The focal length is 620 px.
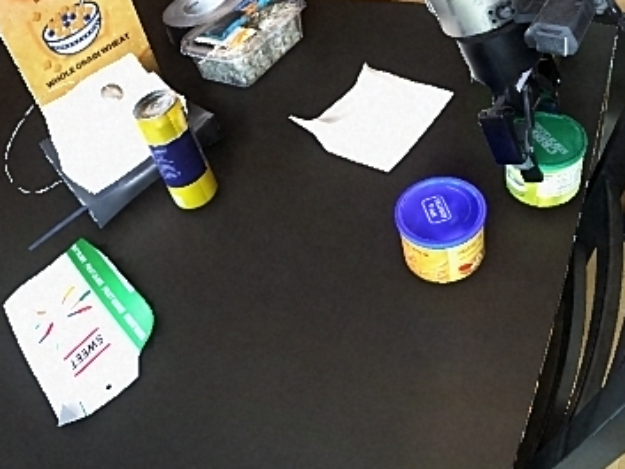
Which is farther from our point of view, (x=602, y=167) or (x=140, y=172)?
(x=140, y=172)

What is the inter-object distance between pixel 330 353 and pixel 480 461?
176 millimetres

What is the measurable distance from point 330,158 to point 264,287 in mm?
197

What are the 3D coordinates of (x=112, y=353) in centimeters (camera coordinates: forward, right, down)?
(63.2, -21.6, 12.5)

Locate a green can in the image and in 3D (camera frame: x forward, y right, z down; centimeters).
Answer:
[567,184], at (59.2, 26.1, -5.1)

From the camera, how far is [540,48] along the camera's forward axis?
0.451m

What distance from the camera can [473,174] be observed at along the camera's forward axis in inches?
26.93

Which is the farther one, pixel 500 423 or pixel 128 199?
pixel 128 199

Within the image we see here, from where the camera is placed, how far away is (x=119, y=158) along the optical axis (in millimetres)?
764

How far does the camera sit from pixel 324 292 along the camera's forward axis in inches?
24.62

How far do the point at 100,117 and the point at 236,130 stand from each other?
19.0 centimetres

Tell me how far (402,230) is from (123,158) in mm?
396

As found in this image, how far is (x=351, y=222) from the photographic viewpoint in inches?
26.74

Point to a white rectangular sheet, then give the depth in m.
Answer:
(404, 112), 0.780 m

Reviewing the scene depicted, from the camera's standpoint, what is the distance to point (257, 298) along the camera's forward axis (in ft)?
2.102

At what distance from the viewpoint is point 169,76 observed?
0.975 meters

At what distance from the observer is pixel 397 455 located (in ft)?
1.628

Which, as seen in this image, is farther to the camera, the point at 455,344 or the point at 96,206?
the point at 96,206

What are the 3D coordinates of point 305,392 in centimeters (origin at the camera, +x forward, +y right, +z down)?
(55.7, -0.9, 14.5)
